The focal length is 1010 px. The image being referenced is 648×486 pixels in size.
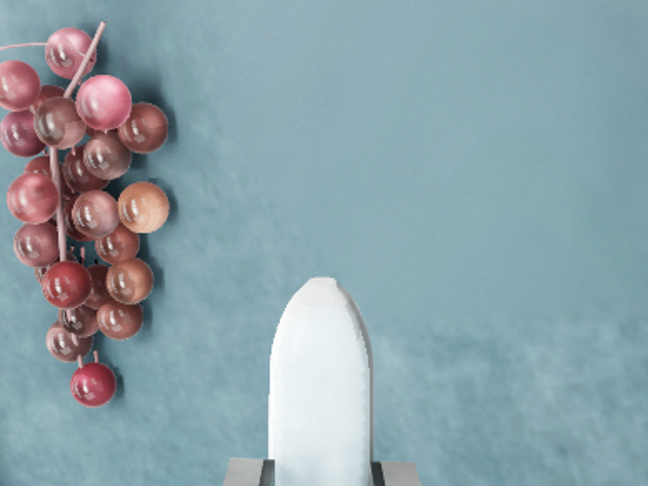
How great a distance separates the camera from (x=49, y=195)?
0.38 meters

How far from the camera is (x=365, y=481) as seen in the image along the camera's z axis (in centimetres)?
15.2

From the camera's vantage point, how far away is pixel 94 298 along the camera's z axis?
1.357 ft

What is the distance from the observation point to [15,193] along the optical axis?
0.38 metres

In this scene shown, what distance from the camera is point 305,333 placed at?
14.0 cm

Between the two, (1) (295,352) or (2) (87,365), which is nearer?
(1) (295,352)

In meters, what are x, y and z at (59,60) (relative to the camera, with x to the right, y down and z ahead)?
(-0.102, -0.071, 0.387)

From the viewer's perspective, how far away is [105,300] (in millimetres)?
416

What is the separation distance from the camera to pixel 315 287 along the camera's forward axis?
0.464ft

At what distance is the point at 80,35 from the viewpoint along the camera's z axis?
389 millimetres

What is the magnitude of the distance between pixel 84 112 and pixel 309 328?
25.2 cm

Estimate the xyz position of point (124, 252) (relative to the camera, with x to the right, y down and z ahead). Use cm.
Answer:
(-8.1, 0.4, 40.6)

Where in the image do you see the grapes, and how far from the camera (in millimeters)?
(45, 242), 406 millimeters

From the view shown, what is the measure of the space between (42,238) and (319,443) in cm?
28.5

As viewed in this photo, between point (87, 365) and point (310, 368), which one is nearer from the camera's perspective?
point (310, 368)

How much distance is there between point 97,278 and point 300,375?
287 millimetres
